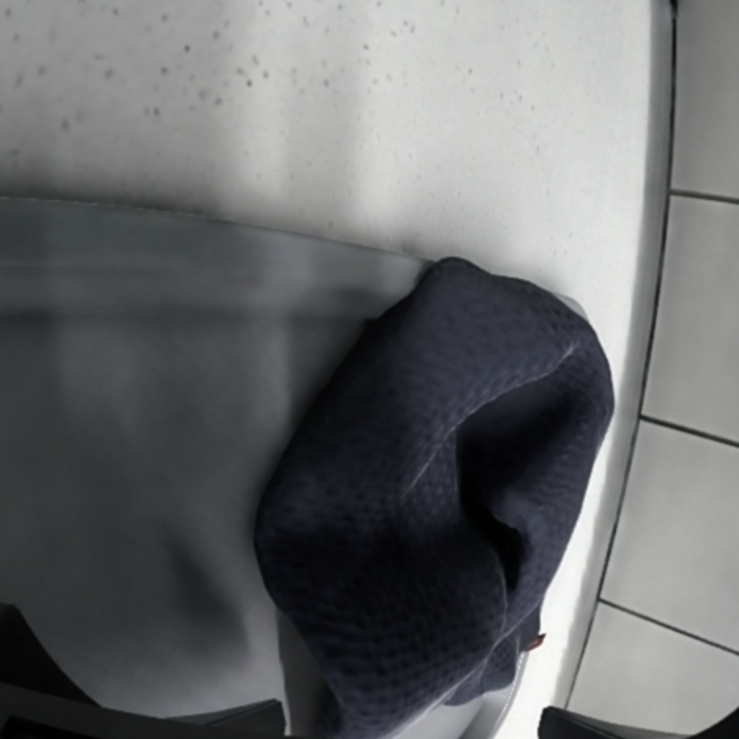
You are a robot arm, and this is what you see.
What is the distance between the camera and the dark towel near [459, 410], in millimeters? Around 153 mm.
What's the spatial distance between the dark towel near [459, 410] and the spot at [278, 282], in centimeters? I get 6.2 cm.
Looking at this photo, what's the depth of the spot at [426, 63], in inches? About 6.8 in from the camera.
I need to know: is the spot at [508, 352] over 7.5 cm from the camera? Yes.
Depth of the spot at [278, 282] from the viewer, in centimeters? Somewhere near 12.7 cm.
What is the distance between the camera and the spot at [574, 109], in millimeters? Maybe 259 mm.
